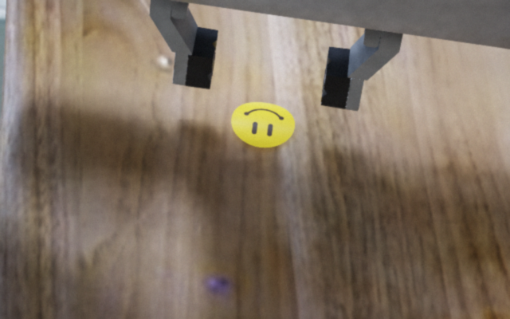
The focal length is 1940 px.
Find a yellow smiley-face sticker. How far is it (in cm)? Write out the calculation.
Location: (262, 133)
Edge pixels: (232, 124), (294, 124)
Size in pixels = 294 - 232 = 62 px
Actual size: about 2.5 cm
Distance = focal length * actual size / size in pixels = 1940 * 2.5 / 62 = 78.2 cm
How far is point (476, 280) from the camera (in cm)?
71.5
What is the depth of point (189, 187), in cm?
73.6
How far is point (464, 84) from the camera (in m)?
0.80
